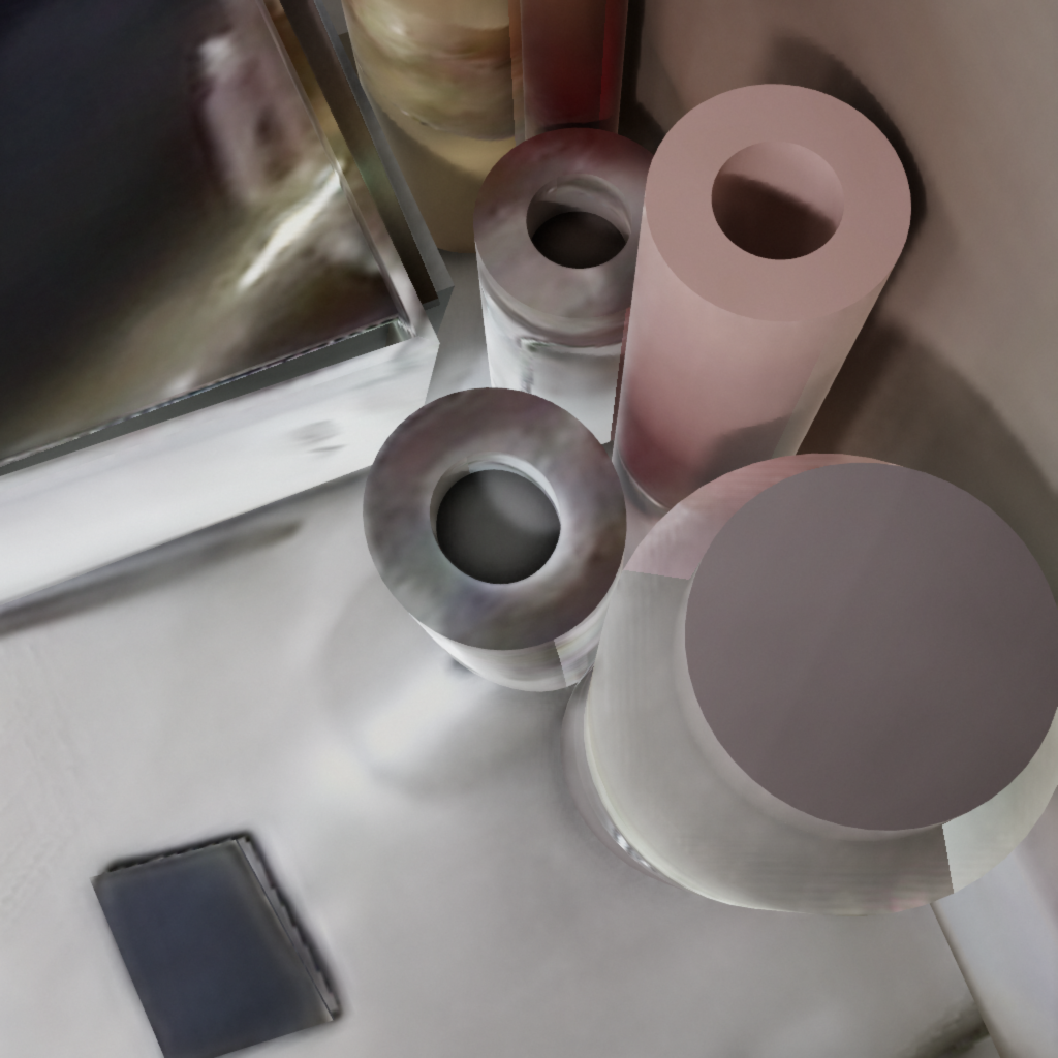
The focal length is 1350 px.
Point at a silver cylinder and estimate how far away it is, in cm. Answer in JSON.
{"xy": [478, 496], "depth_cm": 25.5}
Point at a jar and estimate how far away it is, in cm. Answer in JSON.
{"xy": [919, 747], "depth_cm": 14.8}
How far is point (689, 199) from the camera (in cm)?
16.3
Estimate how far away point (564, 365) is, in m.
0.27
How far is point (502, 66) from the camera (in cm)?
25.8
